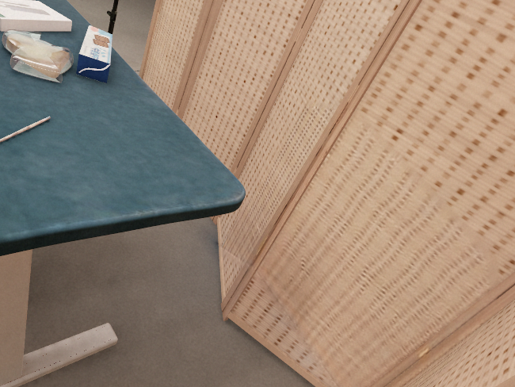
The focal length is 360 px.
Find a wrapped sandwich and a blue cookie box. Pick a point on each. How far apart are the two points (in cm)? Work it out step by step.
Wrapped sandwich: pixel (40, 63), depth ≈ 66.7 cm
Blue cookie box: pixel (93, 43), depth ≈ 79.3 cm
Gap in the image plane ≈ 10.8 cm
Depth gap = 79.3 − 66.7 = 12.6 cm
Straight-line distance = √(gap in the image plane² + depth gap²) = √(10.8² + 12.6²) = 16.6 cm
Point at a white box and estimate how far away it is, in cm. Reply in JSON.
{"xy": [28, 15], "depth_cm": 81.3}
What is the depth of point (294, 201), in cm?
103.2
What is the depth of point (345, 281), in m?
1.057
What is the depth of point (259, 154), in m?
1.419
